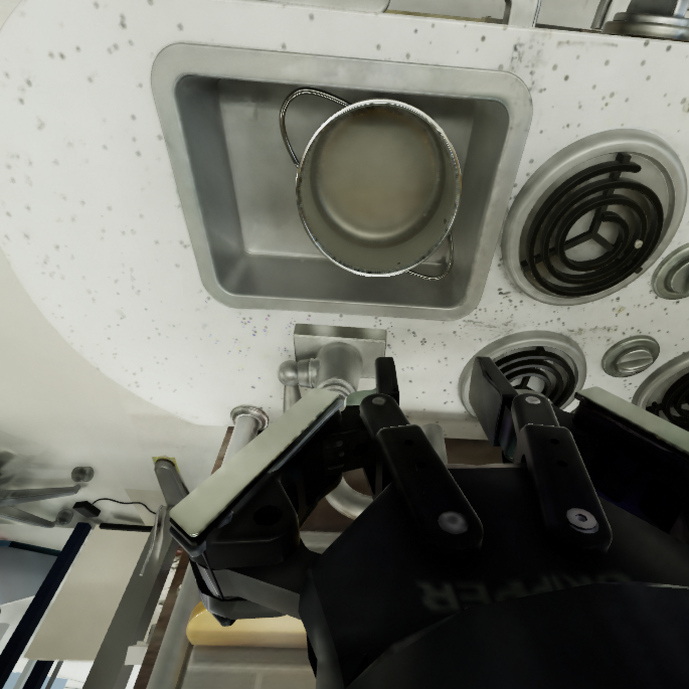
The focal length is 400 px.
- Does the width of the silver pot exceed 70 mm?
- yep
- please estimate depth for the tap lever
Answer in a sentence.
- The camera is separated from the tap lever by 368 mm.
